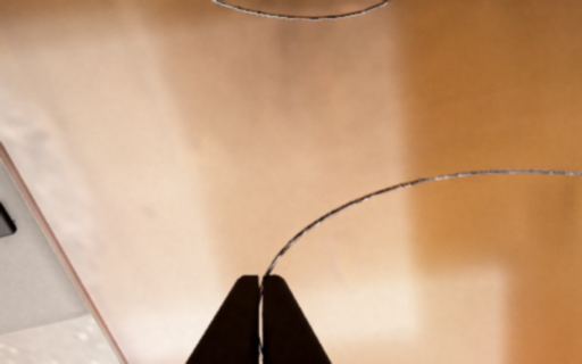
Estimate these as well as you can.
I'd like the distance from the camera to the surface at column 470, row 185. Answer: around 13.5cm
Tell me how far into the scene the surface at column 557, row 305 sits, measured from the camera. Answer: around 15.3cm
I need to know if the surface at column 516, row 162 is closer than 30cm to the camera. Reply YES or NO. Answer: YES
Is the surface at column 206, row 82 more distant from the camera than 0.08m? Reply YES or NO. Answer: YES
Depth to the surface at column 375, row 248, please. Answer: around 14.3cm
